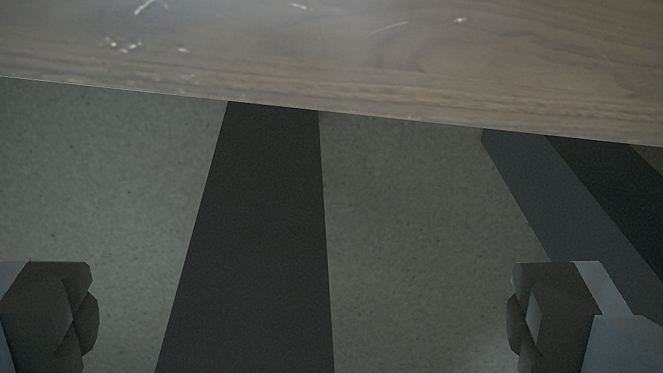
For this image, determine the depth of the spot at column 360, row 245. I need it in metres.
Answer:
About 1.49 metres from the camera.
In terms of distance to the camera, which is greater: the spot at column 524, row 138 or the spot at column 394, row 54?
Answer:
My answer is the spot at column 524, row 138.
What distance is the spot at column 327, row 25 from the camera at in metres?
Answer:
Approximately 0.38 metres.
